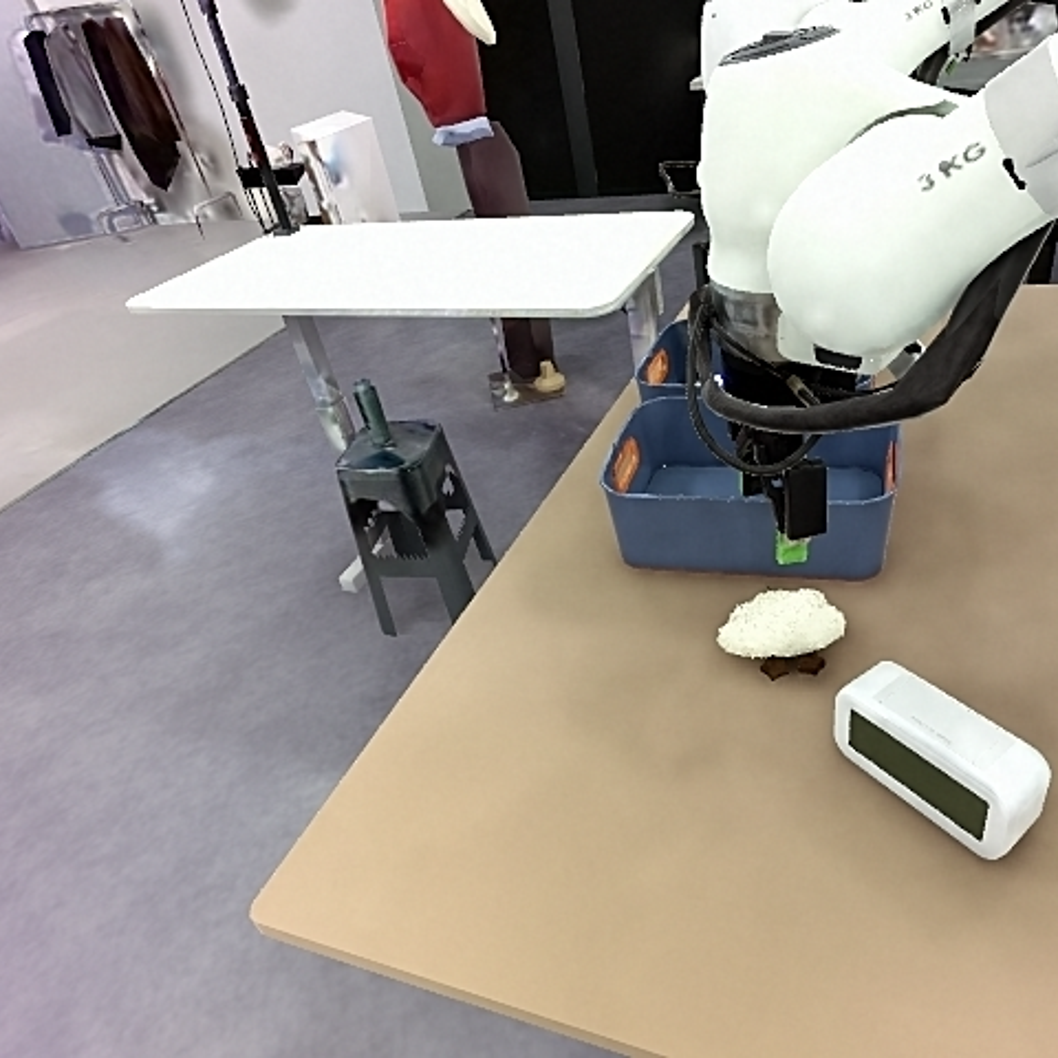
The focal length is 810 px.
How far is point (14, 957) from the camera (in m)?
1.551
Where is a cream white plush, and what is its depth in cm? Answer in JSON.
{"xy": [774, 622], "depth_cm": 67.6}
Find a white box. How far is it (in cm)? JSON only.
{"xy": [997, 787], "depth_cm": 49.0}
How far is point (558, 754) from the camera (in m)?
0.639
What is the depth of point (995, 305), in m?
0.358
